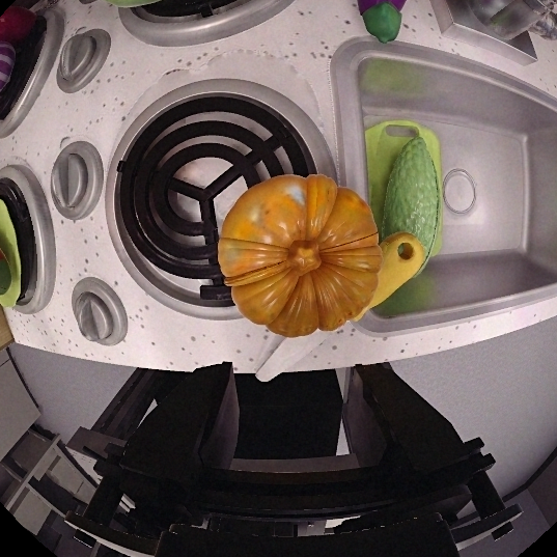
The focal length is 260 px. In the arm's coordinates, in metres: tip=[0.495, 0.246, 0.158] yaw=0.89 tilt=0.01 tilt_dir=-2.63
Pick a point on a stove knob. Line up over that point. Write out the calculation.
Stove knob: pixel (63, 178)
Spot straight below the gripper: (292, 306)
Error right in the picture ≈ -0.145 m
Error up in the picture ≈ 0.085 m
Picture right, in the arm's axes = (cos(yaw), sin(yaw)) = (cos(0.89), sin(0.89)) = (0.629, 0.777)
Picture up, in the arm's axes = (-sin(yaw), cos(yaw)) = (-0.777, 0.629)
Move = error right · picture right + error up · picture up = -0.145 · (0.629, 0.777) + 0.085 · (-0.777, 0.629) = (-0.157, -0.059) m
Goal = tip + move = (0.495, 0.246) + (-0.157, -0.059) = (0.338, 0.187) m
Distance to move = √((-0.157)² + (-0.059)²) = 0.168 m
Lined up before moving (within 0.02 m)? 0.168 ≥ 0.02, so no
